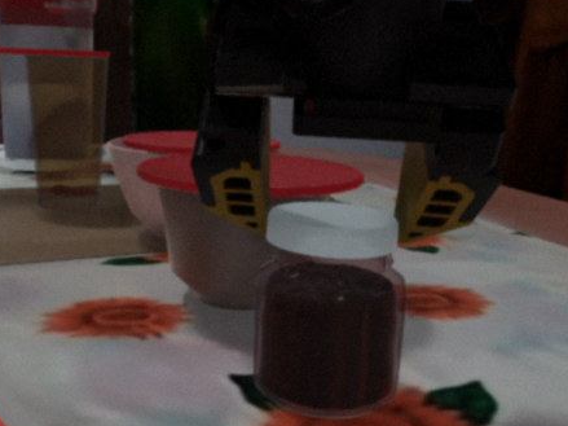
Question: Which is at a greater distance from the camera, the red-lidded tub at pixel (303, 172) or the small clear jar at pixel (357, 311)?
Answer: The red-lidded tub is deeper.

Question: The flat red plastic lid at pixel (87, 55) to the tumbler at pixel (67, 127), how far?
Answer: They're about 6.6 cm apart.

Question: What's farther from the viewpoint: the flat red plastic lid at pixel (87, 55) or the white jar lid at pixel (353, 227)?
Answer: I'd go with the flat red plastic lid.

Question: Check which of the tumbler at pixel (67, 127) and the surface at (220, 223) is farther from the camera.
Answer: The tumbler at pixel (67, 127).

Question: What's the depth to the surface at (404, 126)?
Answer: I'd estimate 23.2 cm.

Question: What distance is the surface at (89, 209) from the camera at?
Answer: Close to 65.9 cm.

